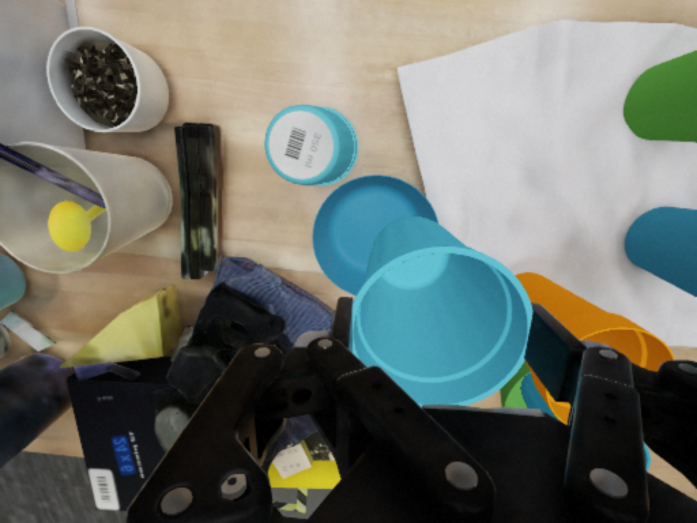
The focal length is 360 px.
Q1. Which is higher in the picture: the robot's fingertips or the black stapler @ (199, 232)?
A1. the black stapler @ (199, 232)

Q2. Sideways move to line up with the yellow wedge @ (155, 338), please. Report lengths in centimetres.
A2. 25.5 centimetres to the left

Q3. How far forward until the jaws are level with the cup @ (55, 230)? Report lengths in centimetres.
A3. 9.4 centimetres

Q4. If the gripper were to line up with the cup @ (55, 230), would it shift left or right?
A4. left

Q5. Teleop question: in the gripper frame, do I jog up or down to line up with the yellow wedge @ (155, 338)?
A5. down

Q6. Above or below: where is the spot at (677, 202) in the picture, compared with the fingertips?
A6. above

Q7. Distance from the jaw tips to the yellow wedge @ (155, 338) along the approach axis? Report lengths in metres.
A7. 0.181 metres

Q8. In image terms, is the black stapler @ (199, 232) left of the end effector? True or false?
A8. true

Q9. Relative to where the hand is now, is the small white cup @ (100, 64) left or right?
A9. left

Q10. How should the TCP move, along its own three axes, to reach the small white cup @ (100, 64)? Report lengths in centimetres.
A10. 26.8 centimetres to the left; 13.7 centimetres up; 19.4 centimetres forward

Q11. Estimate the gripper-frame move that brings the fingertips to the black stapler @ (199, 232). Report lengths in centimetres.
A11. 20.3 centimetres to the left; 1.5 centimetres down; 20.4 centimetres forward

